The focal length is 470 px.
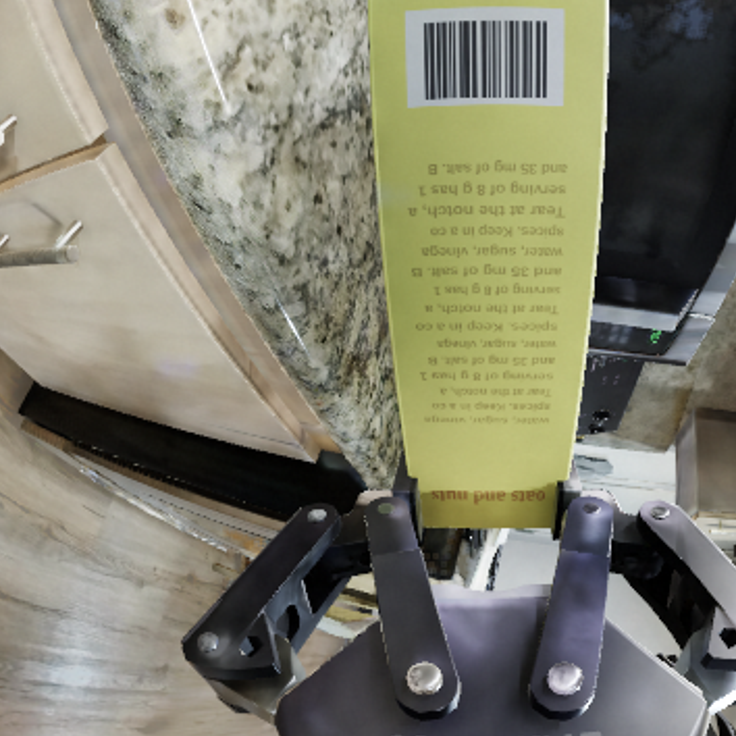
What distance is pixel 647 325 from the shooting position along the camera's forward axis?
361 mm

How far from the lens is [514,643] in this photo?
80 mm

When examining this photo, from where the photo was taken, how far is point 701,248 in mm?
305

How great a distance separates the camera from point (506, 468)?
0.13 meters

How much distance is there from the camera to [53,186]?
0.26m

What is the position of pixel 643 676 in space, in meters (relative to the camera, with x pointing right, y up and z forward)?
(0.049, -0.060, 0.065)

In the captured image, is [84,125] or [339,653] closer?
[339,653]

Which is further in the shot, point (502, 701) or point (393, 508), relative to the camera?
point (393, 508)

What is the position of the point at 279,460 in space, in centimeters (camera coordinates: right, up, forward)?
(-11.1, -11.2, 56.6)

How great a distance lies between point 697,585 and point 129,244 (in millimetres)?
338

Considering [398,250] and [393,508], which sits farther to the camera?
[393,508]

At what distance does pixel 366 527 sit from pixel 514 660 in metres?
0.05

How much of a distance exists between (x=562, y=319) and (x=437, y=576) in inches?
16.02

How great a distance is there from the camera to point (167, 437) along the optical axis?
2.086 feet

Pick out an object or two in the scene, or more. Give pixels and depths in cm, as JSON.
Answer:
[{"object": "yellow green box", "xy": [450, 123], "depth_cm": 8.4}]

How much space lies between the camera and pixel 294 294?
24.4 centimetres

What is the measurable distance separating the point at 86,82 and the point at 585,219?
0.885 ft

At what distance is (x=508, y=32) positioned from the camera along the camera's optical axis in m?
0.07
